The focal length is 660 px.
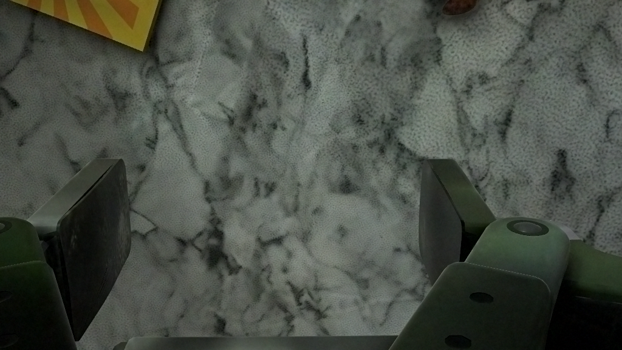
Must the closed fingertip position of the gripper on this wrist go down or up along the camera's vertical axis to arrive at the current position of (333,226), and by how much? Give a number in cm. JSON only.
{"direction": "down", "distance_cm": 2.9}

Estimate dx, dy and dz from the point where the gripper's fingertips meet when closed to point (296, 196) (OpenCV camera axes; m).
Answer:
(-0.002, 0.009, 0.274)

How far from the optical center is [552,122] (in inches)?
15.61

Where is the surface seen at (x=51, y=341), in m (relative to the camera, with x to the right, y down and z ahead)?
(-0.024, 0.015, 0.060)

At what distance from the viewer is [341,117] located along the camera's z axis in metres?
0.404

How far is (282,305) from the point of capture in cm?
44.4

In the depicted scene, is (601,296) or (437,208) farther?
(437,208)

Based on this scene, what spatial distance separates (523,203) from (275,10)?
194 millimetres

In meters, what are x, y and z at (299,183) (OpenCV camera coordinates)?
(-0.008, 0.005, 0.418)

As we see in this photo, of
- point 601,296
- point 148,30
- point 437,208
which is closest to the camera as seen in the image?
point 601,296

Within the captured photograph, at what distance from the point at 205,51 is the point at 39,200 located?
0.493ft

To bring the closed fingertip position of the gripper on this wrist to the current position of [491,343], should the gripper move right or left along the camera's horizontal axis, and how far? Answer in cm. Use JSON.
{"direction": "right", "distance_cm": 2.4}

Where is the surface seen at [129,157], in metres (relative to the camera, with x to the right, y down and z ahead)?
(-0.116, -0.011, 0.421)

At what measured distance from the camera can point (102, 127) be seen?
0.416m

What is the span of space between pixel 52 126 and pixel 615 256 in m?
0.386

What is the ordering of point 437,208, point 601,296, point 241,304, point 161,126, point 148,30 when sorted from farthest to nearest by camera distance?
point 241,304
point 161,126
point 148,30
point 437,208
point 601,296

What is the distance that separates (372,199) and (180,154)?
0.125m

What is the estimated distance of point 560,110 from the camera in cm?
39.4

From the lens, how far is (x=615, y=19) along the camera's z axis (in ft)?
1.238

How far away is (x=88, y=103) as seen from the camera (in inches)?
16.25

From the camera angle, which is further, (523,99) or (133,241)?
(133,241)

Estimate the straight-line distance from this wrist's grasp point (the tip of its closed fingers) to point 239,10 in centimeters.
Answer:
26.6

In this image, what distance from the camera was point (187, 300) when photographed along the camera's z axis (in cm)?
44.7

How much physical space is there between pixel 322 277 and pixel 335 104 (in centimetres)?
11.6

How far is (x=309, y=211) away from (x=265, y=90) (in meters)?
0.083

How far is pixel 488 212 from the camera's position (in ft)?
0.353
